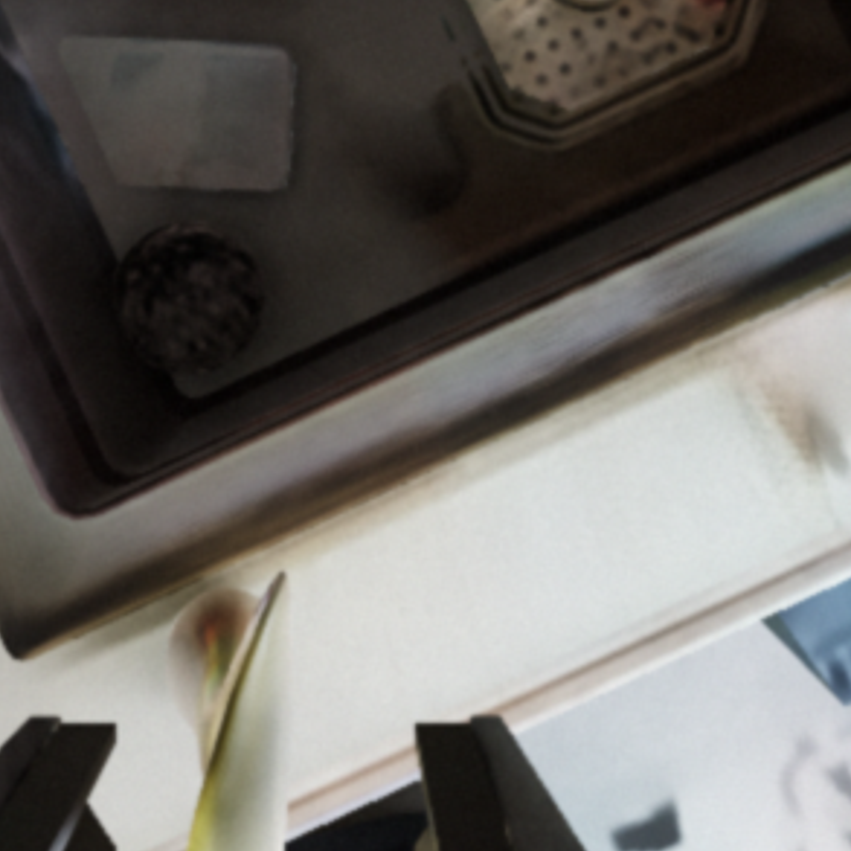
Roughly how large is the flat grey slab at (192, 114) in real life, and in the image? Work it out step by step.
Physical span ≈ 9.0 cm
Endpoints: (84, 110), (292, 118)
Apparent span = sqrt((292 - 84)^2 + (118 - 110)^2) = 208 px
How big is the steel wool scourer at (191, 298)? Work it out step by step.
Physical span ≈ 6.5 cm
Endpoints: (156, 226), (225, 365)
Apparent span = sqrt((225 - 156)^2 + (365 - 226)^2) = 155 px
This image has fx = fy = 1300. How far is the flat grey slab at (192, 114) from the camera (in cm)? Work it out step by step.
Distance = focal length * physical span / apparent span = 1300 * 9.0 / 208 = 56.2 cm
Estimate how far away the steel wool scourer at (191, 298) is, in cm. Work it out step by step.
Distance = focal length * physical span / apparent span = 1300 * 6.5 / 155 = 54.5 cm
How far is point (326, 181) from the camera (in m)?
0.570
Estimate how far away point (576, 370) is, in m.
0.351
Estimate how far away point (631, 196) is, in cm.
55.5
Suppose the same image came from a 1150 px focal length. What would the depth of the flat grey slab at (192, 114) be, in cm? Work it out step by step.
Distance = focal length * physical span / apparent span = 1150 * 9.0 / 208 = 49.8 cm
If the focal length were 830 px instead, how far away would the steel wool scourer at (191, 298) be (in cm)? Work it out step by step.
Distance = focal length * physical span / apparent span = 830 * 6.5 / 155 = 34.8 cm
